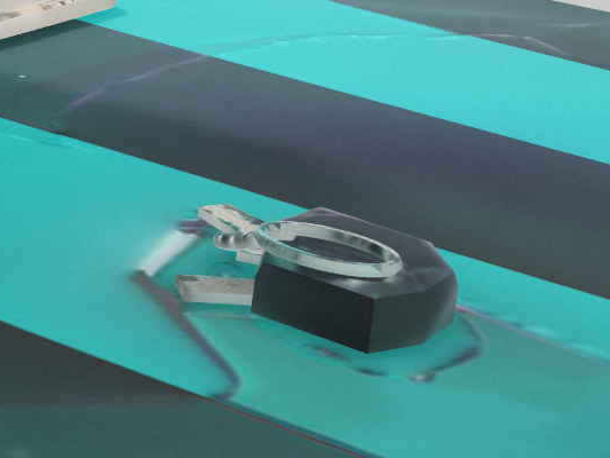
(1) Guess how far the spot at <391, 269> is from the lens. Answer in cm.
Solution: The depth is 35.6 centimetres.
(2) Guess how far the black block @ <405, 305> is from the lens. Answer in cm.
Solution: The depth is 35.6 centimetres.
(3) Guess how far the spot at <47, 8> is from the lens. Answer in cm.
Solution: The depth is 54.8 centimetres.
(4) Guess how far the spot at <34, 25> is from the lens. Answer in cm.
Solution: The depth is 54.3 centimetres.
